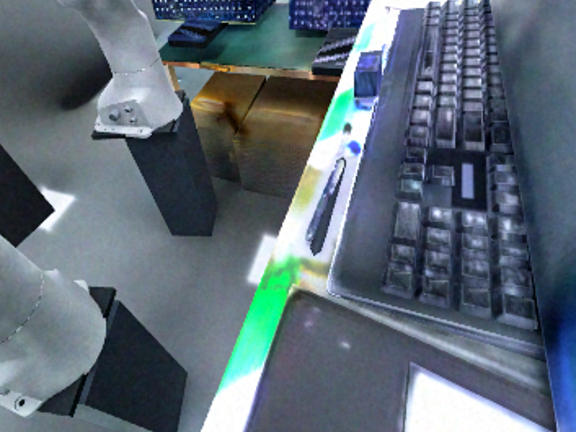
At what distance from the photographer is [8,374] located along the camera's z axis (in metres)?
0.336

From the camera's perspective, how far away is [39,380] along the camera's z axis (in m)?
0.370

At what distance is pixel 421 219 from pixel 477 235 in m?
0.033

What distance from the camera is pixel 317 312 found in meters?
0.232

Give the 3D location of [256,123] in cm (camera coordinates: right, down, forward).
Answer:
(-11.1, -30.2, 106.8)

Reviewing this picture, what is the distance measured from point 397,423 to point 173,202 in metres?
0.858

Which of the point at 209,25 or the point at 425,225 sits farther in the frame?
the point at 209,25

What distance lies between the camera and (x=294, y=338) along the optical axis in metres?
0.222

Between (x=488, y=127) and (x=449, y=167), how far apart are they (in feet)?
0.210

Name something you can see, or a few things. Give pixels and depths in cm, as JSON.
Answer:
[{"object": "white ledge", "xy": [224, 424], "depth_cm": 19.5}, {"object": "black pen", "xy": [323, 217], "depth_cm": 27.4}, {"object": "black mouse mat", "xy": [315, 426], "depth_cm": 19.5}, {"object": "board", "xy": [209, 0], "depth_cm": 97.7}, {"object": "dark slotted block", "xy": [196, 31], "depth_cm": 98.0}, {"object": "small blue block", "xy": [369, 66], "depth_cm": 35.6}]

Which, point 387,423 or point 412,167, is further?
point 412,167

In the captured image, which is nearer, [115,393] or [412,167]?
[412,167]

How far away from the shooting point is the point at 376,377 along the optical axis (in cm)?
21.1

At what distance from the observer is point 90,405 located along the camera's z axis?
1.374 ft

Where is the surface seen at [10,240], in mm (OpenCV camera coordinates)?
(-991, 92, 1026)

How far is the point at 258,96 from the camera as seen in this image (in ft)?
3.790

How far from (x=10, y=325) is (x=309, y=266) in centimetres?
31.2

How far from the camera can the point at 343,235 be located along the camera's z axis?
10.49 inches
